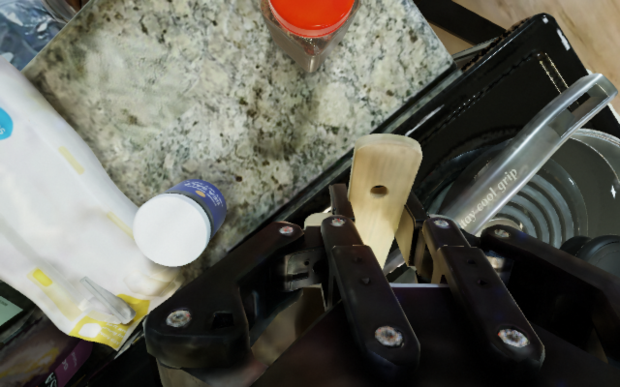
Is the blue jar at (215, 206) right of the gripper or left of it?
left
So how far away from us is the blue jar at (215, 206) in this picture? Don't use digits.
three hundred forty-eight millimetres
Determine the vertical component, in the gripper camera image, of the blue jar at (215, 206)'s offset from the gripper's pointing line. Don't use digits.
seventy-eight millimetres down
